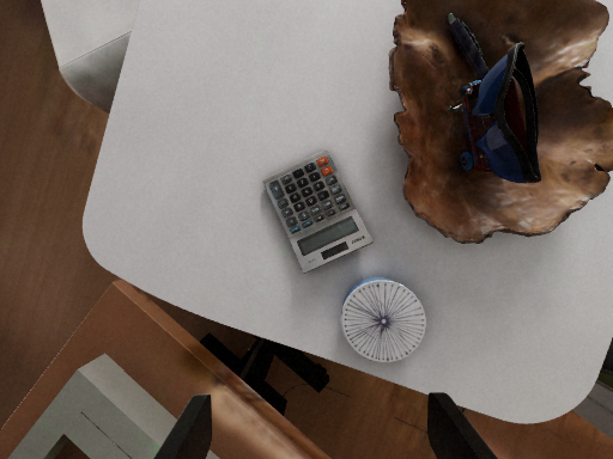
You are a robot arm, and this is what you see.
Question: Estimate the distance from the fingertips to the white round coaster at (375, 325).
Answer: Roughly 204 millimetres

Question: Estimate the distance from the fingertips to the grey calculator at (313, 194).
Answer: Roughly 238 millimetres

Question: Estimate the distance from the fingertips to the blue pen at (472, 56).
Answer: Roughly 379 millimetres

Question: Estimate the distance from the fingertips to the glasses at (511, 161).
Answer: Roughly 268 millimetres

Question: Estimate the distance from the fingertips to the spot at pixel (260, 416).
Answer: Roughly 290 millimetres

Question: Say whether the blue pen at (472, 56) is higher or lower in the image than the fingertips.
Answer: Higher

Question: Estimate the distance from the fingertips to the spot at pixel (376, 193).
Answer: Roughly 263 millimetres

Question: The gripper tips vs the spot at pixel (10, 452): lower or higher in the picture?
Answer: Higher

